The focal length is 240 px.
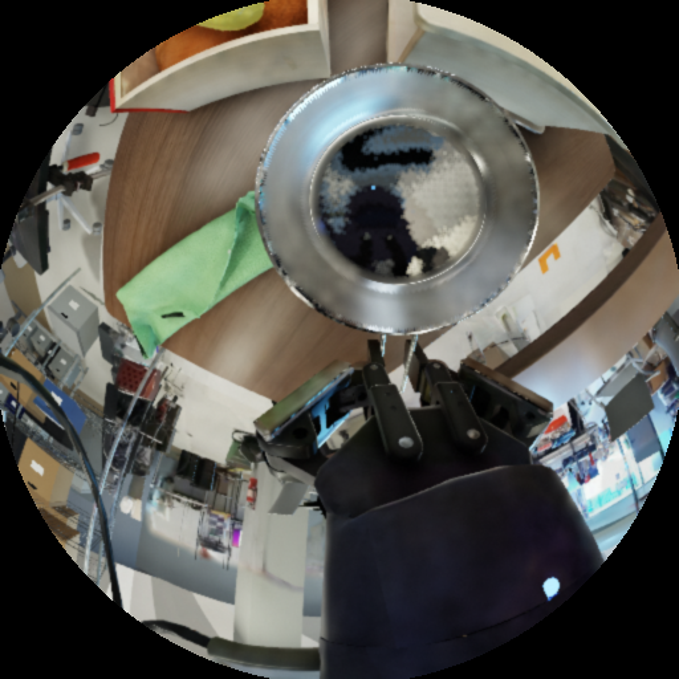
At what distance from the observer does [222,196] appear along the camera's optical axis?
0.566 feet

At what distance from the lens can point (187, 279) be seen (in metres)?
0.22

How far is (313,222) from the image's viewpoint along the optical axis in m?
0.11

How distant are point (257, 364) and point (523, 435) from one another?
325mm

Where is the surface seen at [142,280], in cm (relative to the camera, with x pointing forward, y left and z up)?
(20.7, 23.1, 6.9)

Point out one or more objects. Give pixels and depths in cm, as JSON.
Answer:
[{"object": "silver pan", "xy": [383, 235], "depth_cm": 11.6}, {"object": "green cloth", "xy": [208, 256], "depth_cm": 19.7}]

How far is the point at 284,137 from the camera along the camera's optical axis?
0.07m

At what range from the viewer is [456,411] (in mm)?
81

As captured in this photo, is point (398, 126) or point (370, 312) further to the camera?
point (370, 312)

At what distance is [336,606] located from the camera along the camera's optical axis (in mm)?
27

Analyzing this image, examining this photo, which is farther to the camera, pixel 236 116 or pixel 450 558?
pixel 236 116

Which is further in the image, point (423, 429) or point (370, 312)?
point (370, 312)

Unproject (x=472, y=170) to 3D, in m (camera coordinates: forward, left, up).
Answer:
(0.086, -0.068, 0.086)

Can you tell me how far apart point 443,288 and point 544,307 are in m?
1.48

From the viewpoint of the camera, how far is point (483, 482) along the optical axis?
3.4 cm

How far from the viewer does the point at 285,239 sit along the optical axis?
104mm

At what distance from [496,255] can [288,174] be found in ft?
0.38

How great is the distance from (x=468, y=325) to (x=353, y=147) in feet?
4.25
